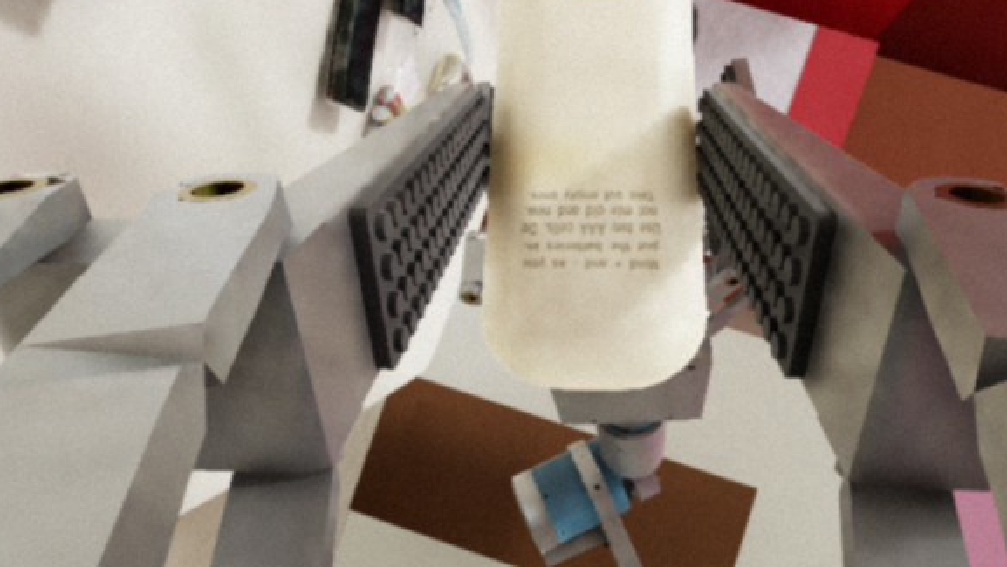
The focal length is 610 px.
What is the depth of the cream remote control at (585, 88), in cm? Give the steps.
True span ≈ 4.2 cm
Edge pixels: (494, 88), (694, 88)
Span in the image = 694 - 494 = 200 px
Distance = focal length × true span / span in the image = 610 × 4.2 / 200 = 12.8 cm
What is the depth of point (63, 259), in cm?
5.0
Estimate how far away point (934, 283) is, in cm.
3.9
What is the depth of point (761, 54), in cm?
96.9
